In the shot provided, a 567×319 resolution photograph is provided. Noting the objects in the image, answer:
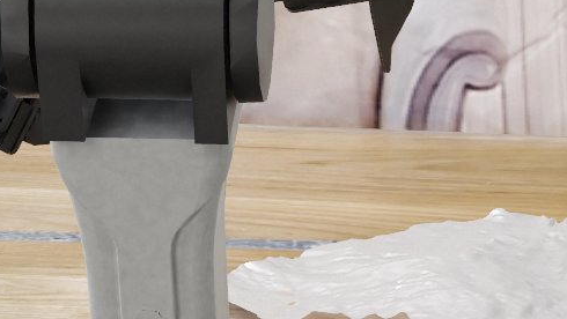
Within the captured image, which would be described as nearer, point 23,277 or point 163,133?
point 163,133

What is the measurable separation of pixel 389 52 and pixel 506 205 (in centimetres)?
58.0

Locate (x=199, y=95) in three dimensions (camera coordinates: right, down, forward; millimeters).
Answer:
(-29, -22, 1021)

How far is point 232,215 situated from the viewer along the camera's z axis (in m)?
1.989

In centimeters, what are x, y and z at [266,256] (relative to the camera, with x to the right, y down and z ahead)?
(-1.1, 6.3, 191.1)

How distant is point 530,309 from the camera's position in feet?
5.889

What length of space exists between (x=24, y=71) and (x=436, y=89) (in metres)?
1.181

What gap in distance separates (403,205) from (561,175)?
0.129 metres

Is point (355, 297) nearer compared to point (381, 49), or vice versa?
point (381, 49)

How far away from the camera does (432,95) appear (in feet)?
7.180

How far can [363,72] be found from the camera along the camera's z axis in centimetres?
218.3

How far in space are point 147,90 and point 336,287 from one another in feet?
2.703

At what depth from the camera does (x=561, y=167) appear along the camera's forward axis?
2081 mm

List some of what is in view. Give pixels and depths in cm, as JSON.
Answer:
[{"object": "crumpled sheet", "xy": [514, 280], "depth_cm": 182.6}]

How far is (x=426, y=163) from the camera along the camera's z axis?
6.863 ft

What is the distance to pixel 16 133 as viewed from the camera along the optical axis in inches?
61.99

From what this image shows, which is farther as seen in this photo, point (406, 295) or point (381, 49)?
point (406, 295)

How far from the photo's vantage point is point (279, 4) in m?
2.179
